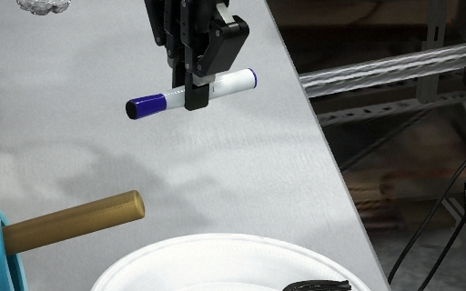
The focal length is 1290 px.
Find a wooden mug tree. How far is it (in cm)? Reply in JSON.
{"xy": [82, 224], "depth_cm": 49.2}
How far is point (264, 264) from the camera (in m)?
1.043
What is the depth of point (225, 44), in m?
1.052
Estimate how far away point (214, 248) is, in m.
1.047
